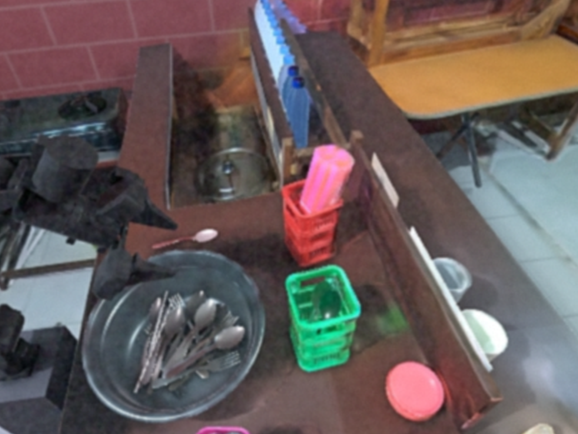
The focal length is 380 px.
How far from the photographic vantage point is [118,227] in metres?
0.480

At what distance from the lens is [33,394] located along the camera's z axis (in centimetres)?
68.2

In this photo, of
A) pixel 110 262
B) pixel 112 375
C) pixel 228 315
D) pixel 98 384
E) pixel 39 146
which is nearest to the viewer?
pixel 39 146

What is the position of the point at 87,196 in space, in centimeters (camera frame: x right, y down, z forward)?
(-26.5, -2.7, 48.1)

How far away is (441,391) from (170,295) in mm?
526

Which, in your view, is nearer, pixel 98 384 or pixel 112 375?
pixel 98 384

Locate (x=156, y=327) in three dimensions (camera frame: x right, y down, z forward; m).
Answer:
(-0.260, 0.215, 0.742)

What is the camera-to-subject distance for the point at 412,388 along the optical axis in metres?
0.662

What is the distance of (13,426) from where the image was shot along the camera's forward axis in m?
0.754

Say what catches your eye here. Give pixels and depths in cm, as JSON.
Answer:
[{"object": "grey metal basin", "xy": [103, 333], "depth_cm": 67.3}]

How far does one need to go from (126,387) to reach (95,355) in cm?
8.7

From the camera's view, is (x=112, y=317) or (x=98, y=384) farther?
(x=112, y=317)

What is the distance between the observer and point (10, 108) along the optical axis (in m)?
1.495

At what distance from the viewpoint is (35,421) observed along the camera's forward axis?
754 mm

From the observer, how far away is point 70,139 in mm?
425

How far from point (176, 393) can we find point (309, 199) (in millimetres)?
435

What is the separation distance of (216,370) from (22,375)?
369mm

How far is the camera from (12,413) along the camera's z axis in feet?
2.332
